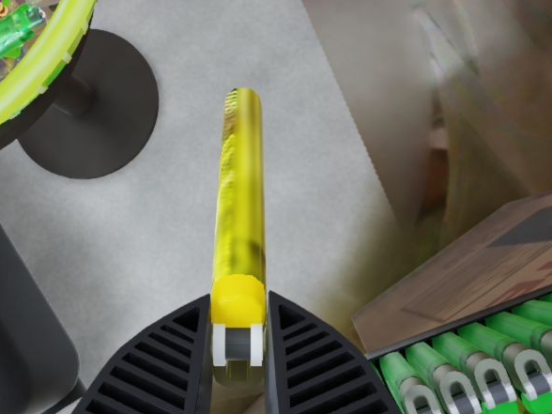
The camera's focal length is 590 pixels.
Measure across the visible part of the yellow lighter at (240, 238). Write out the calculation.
Actual span ~ 1.0 cm
Edge pixels: (215, 238), (265, 238)
Span in pixels = 265 - 215 = 50 px
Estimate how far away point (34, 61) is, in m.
0.341
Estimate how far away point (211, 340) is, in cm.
10.9
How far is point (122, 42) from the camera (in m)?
0.842
